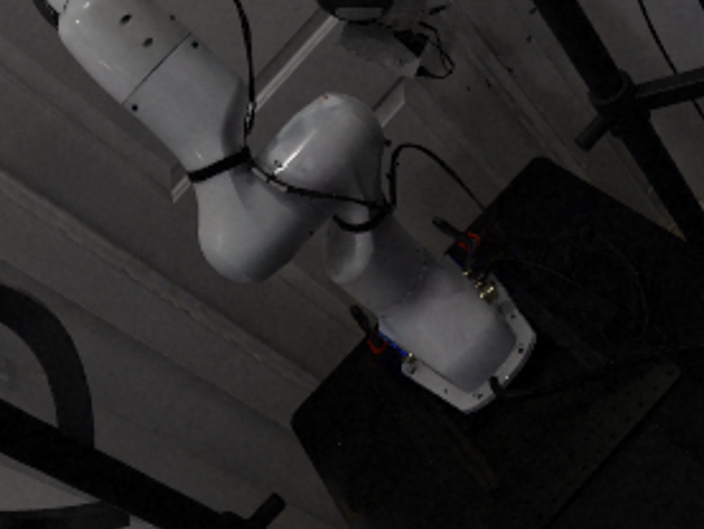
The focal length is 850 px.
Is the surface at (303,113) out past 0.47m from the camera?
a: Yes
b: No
a: Yes
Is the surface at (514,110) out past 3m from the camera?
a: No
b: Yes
a: No
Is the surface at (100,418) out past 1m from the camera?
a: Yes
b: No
a: Yes
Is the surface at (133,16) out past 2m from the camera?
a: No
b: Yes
a: No
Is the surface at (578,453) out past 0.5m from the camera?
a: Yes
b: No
a: Yes
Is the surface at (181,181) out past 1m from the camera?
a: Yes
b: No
a: Yes
